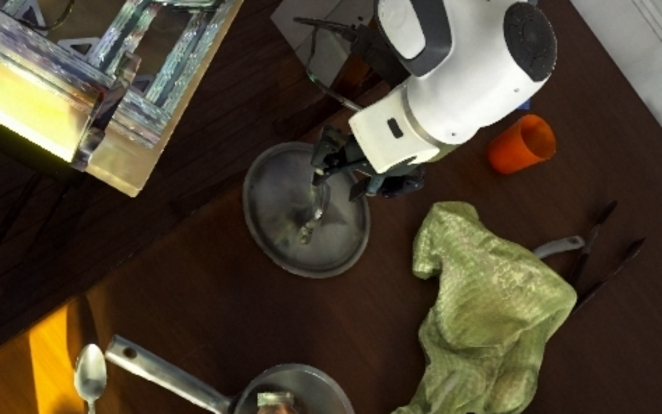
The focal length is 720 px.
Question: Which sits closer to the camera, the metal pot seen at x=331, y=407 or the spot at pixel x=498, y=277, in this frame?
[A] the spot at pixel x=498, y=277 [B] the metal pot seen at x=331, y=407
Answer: B

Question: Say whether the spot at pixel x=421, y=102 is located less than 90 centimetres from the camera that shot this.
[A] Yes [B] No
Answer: A

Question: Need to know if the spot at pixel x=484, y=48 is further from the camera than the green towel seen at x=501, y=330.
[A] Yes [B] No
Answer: B

